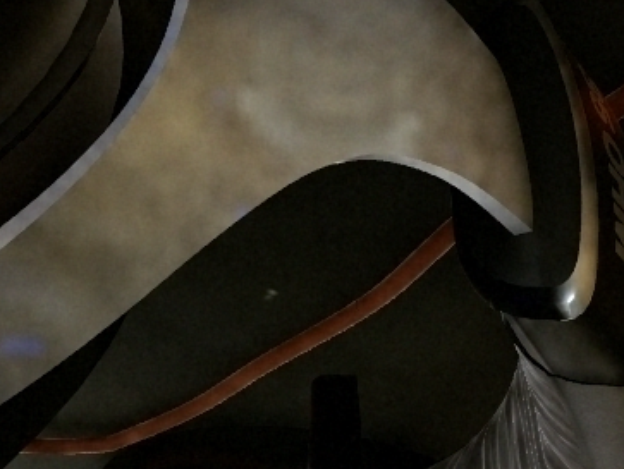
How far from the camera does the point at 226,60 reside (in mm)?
77

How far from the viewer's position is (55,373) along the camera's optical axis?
0.078 m

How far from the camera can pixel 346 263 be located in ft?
0.616

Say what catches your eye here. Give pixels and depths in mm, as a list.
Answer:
- red cable (389, 286): 186 mm

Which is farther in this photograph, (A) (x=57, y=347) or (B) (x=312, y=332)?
(B) (x=312, y=332)

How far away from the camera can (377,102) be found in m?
0.084

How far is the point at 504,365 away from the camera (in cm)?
20.8

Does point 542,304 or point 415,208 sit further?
point 415,208

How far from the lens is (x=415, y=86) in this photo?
86 millimetres

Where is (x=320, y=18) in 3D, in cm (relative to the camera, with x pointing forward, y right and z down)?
(8.5, 0.1, -1.7)

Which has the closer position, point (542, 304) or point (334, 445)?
point (542, 304)

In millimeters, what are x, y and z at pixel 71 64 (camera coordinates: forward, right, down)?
(77, -17, -12)

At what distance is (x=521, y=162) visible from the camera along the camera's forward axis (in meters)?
0.098

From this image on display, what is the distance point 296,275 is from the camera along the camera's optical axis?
19.3 centimetres

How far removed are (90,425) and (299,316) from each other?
78 mm

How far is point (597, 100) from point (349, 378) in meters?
0.066

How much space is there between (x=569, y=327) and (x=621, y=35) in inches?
2.34

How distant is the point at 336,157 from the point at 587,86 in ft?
0.132
